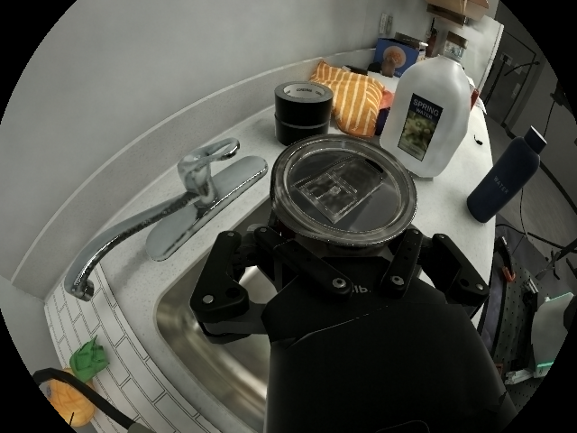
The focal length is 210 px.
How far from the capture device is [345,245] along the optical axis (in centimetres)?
9.4

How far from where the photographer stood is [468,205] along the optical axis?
1.043ft

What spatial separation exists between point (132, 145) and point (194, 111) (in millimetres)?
135

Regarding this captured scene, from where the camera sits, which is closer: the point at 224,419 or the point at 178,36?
the point at 224,419

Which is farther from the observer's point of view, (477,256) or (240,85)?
(240,85)

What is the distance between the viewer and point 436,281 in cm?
10.3

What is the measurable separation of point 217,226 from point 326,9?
662 mm

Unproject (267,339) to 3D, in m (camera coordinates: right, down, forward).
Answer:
(-0.040, 0.230, 0.342)

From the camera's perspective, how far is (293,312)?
0.232 ft

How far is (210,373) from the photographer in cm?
24.3

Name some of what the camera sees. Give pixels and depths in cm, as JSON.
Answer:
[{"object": "orange cloth", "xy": [361, 113], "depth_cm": 41.6}, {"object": "white plastic jug", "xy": [425, 126], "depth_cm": 27.4}, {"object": "dark blue bottle", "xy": [508, 182], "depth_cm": 21.0}, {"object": "silver faucet spout", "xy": [85, 290], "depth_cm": 11.0}]

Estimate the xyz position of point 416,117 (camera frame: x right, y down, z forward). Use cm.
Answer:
(21.3, -16.5, 27.7)

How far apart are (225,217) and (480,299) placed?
0.312 metres

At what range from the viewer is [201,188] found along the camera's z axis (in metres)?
0.268

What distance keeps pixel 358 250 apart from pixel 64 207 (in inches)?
16.86

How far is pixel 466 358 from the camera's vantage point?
2.5 centimetres

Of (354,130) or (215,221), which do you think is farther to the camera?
(354,130)

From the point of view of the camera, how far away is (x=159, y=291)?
0.243 metres
